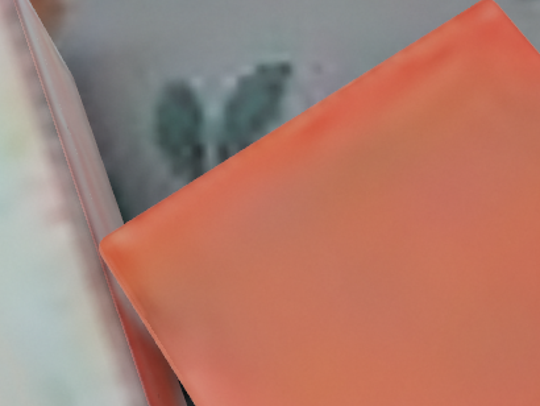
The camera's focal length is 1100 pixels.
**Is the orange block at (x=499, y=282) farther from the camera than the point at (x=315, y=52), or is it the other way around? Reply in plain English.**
Of the orange block at (x=499, y=282) and the point at (x=315, y=52), the more distant from the viewpoint is the point at (x=315, y=52).

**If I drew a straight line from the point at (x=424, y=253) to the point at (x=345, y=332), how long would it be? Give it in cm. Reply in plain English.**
The estimated distance from the point at (x=345, y=332) to the point at (x=424, y=253) is 1.5 cm.

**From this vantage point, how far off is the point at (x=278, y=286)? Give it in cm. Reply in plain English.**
The point at (x=278, y=286) sits 14.9 cm from the camera.

